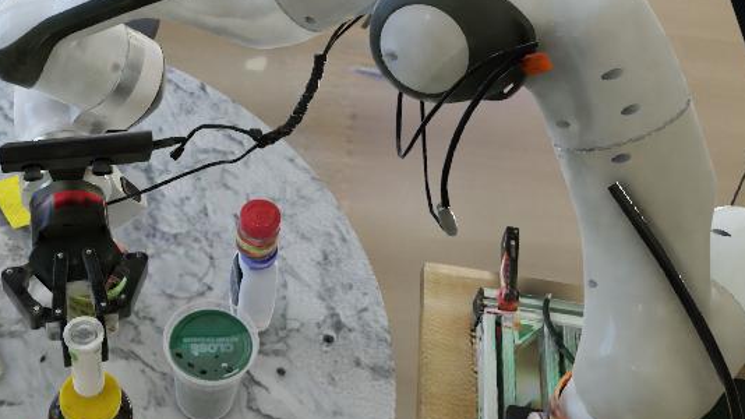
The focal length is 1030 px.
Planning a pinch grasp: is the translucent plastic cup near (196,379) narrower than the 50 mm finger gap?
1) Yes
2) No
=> 2
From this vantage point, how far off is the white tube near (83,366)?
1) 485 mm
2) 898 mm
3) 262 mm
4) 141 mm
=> 2
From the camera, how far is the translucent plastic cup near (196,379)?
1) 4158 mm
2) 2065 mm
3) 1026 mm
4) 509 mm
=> 3
